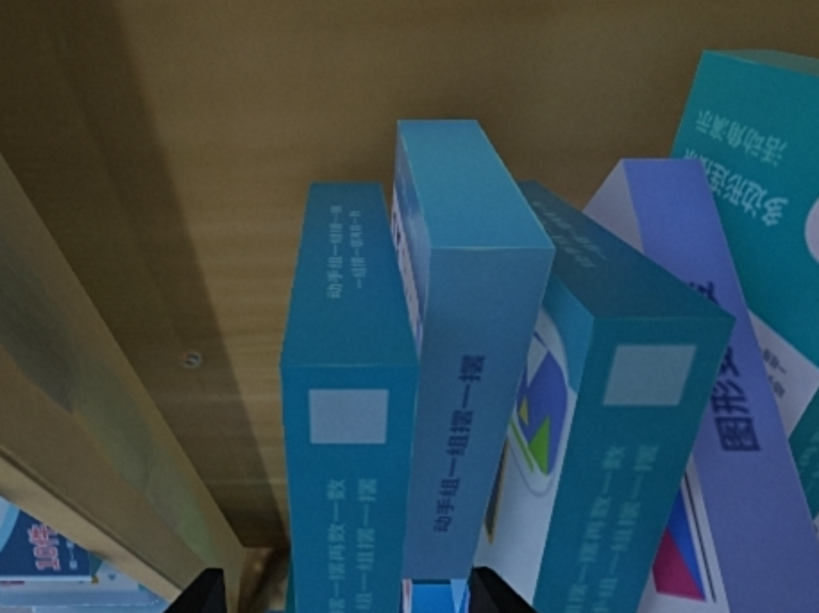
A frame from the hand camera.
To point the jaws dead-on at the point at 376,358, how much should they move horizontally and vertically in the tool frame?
Needs 0.6 cm right and 3.6 cm up to point at the point at 376,358.
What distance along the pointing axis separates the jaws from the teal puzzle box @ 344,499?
Roughly 2.5 cm ahead of the tips.
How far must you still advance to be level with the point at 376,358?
Something like 2.0 cm.
